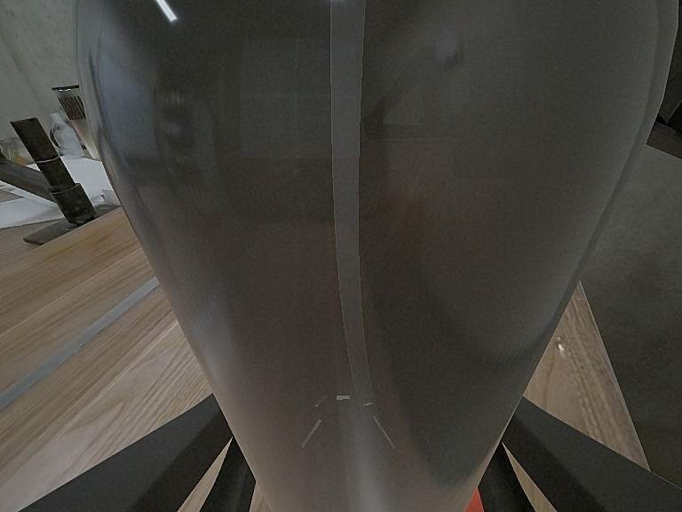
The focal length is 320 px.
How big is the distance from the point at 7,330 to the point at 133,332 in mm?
146

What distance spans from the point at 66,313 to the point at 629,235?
1088 mm

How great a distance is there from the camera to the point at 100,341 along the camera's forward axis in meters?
0.32

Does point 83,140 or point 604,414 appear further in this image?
point 83,140

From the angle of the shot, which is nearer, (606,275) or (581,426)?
(581,426)

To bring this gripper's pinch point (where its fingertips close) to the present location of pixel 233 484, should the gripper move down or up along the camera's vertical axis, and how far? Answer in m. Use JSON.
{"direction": "down", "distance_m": 0.021}

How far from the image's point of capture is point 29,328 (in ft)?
1.11

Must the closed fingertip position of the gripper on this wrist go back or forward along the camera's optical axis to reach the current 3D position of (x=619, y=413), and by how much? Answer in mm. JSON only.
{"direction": "forward", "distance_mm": 118}

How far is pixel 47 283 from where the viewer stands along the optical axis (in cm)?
40.7

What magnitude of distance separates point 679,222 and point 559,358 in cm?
75.0

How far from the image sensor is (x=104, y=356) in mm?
300

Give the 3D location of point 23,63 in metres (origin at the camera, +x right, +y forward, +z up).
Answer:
(-1.190, 1.186, 0.721)

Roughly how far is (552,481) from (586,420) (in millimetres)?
229

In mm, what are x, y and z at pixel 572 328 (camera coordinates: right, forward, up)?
(212, 290, -66)

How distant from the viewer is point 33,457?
8.92 inches

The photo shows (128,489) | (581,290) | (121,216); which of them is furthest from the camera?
(121,216)

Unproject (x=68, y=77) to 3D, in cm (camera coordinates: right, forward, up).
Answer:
(-98.5, 114.6, 64.4)

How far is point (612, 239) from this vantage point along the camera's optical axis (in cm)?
78.1

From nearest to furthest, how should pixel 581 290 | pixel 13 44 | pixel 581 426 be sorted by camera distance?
1. pixel 581 426
2. pixel 581 290
3. pixel 13 44

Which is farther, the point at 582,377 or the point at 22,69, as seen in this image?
the point at 22,69

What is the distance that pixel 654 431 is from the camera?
1.02 metres

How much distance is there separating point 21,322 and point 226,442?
42.6 centimetres

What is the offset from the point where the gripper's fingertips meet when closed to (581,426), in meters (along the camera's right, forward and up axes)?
(0.159, 0.113, -0.080)

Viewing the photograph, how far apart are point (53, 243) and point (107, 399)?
14.82 inches

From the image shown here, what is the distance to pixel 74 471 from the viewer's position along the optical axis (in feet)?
0.71

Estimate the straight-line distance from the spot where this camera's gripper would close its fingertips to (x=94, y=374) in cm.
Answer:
29.6

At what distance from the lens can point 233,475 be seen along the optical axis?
0.08 metres
